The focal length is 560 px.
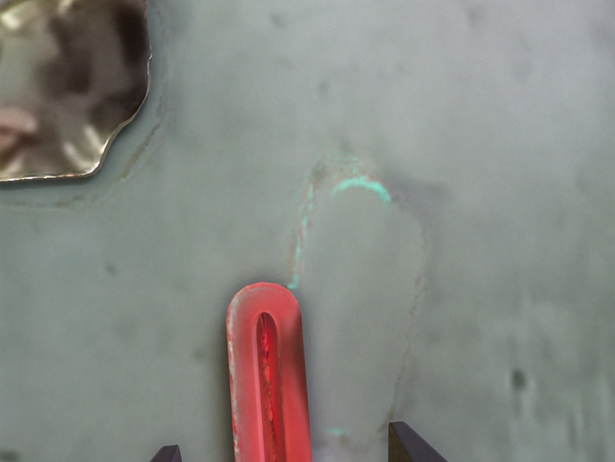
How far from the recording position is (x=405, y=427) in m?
0.102

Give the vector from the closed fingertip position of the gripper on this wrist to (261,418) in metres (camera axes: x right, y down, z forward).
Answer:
(-0.007, 0.001, 0.027)

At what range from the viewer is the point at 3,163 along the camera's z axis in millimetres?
139

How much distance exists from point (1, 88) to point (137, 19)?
0.133 ft

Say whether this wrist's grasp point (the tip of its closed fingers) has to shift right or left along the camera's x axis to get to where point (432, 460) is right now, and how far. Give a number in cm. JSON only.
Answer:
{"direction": "right", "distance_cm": 2.4}

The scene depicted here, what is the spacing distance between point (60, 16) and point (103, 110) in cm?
2.5

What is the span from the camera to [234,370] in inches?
4.89

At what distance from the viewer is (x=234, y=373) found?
4.89 inches

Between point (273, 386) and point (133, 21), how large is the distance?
0.092m

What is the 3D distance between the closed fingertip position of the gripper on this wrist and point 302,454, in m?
0.016

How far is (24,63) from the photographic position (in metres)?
0.138

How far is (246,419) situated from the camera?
123 millimetres

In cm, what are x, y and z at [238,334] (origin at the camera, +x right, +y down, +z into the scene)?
(-1.5, 2.3, 12.5)

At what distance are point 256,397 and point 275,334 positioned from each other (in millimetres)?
18

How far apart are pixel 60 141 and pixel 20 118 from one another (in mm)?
10

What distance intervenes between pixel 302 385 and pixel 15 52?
0.108 metres

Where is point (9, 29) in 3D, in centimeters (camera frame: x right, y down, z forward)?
(-7.6, -5.1, 14.3)

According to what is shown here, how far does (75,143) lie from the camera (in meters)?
0.141

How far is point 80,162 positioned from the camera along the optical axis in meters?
0.141

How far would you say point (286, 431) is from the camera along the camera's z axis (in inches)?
4.86

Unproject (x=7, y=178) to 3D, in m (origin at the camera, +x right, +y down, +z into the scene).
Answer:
(-0.075, -0.013, 0.140)
